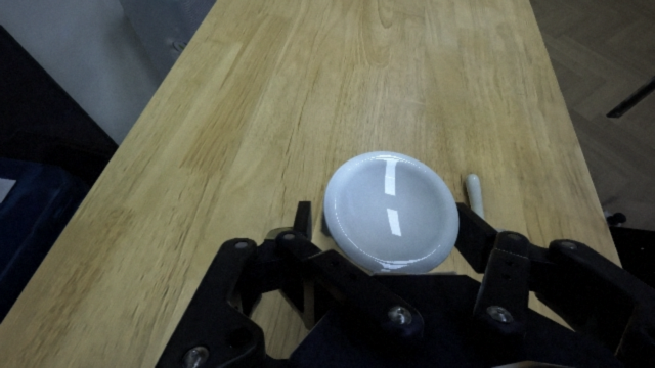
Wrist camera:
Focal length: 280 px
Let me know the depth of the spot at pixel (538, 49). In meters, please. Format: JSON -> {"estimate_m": 0.428}
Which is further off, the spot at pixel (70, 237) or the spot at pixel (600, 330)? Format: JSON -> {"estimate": "spot at pixel (70, 237)"}
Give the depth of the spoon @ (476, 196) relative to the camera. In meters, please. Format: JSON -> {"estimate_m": 0.280}
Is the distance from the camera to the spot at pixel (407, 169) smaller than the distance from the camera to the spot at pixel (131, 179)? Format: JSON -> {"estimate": true}
